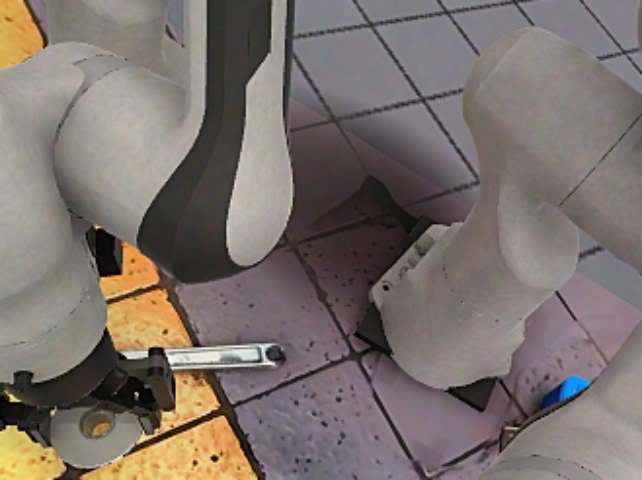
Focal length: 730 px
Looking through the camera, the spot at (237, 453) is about seventy-two centimetres away.
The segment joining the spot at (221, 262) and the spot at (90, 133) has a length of ten centimetres.
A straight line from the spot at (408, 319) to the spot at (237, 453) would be twenty-three centimetres long.
